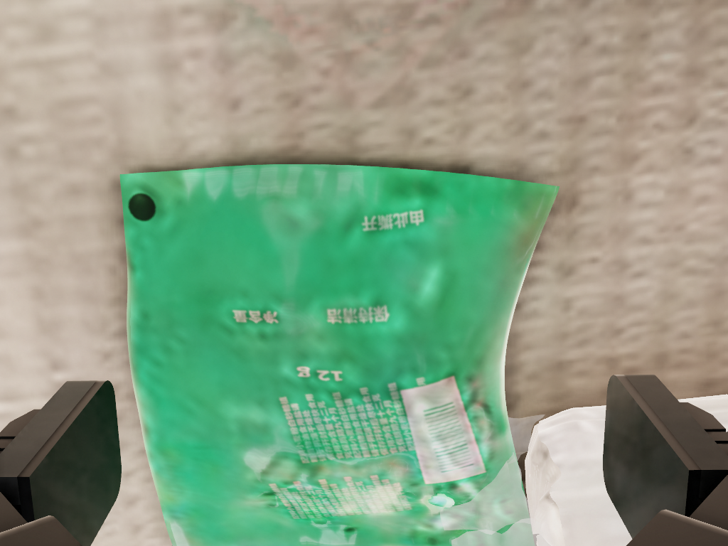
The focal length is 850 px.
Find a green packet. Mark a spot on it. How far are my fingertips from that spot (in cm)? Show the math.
Where the fingertips would meet: at (361, 414), depth ≈ 15.4 cm
Green packet: at (295, 360), depth ≈ 16.8 cm
Forward = object depth - fingertip depth = 16.8 - 15.4 = 1.4 cm
Right of the fingertips ≈ -1.3 cm
Down from the fingertips ≈ -0.9 cm
Straight-line distance = √(forward² + right² + down²) = √(1.4² + (-1.3)² + (-0.9)²) = 2.1 cm
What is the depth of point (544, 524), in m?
0.17
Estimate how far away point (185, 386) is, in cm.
18.0
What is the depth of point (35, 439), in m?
0.12
